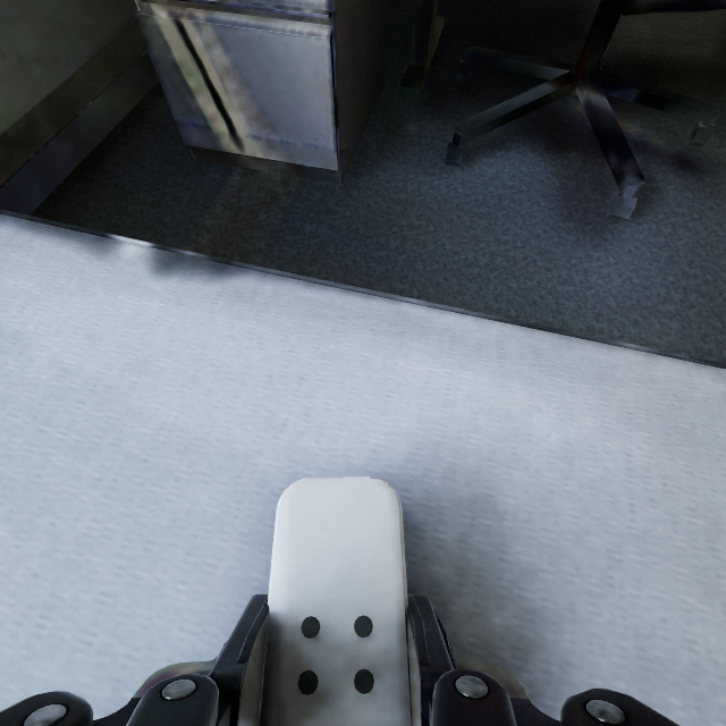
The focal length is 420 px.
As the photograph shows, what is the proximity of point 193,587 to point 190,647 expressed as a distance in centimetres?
1.5

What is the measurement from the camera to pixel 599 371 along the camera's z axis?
0.171m

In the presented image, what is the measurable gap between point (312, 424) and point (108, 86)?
1.314 meters

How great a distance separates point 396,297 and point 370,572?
12.0 centimetres

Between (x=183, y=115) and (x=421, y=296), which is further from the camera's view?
(x=183, y=115)

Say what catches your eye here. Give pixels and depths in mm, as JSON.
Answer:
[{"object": "filing cabinet drawer", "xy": [234, 101], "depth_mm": 871}]

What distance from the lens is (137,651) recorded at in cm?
12.1

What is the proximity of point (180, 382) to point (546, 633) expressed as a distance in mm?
149

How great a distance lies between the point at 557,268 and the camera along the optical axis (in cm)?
85.5

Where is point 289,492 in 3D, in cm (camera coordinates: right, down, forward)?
(-2.0, 3.5, 11.2)

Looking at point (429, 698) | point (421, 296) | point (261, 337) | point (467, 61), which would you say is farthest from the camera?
point (467, 61)

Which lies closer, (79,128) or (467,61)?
(79,128)

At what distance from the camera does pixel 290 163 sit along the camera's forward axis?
0.976m

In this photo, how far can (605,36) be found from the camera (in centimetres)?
89.9

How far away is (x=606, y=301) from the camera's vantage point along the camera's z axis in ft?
2.665

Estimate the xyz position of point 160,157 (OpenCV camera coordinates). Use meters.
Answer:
(-0.501, -0.509, 1.038)

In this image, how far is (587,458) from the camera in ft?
0.495

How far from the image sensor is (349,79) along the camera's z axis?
872 millimetres
